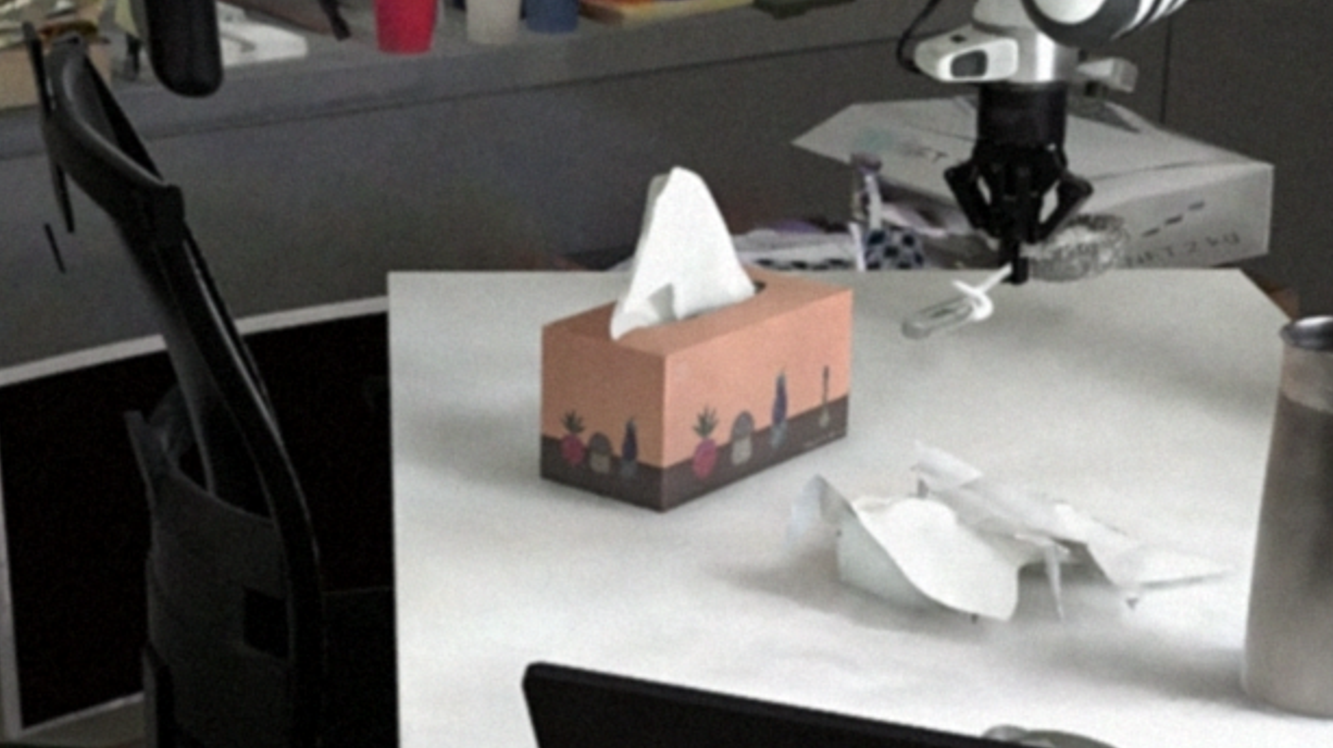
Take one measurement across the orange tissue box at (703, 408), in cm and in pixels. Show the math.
Actual span ≈ 13.3 cm
Opposite edges: (675, 315), (726, 486)
Span in the image = √((726 - 675)² + (486 - 315)²) = 178 px
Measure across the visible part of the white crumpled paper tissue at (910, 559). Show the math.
Actual span ≈ 7.3 cm
Opposite edges: (898, 602), (927, 500)
Span in the image = √((927 - 898)² + (602 - 500)²) = 106 px
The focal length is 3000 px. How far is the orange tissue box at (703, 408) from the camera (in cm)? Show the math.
Distance = focal length × actual span / span in the image = 3000 × 13.3 / 178 = 224.2 cm
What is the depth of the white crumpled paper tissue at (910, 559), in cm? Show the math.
Distance = focal length × actual span / span in the image = 3000 × 7.3 / 106 = 206.6 cm
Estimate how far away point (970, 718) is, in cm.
182.8
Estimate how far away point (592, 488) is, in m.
2.21
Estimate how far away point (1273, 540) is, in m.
1.82
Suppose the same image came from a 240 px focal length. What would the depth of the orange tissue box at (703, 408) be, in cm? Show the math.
Distance = focal length × actual span / span in the image = 240 × 13.3 / 178 = 17.9 cm
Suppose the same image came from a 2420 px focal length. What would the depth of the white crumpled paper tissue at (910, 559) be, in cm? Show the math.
Distance = focal length × actual span / span in the image = 2420 × 7.3 / 106 = 166.7 cm
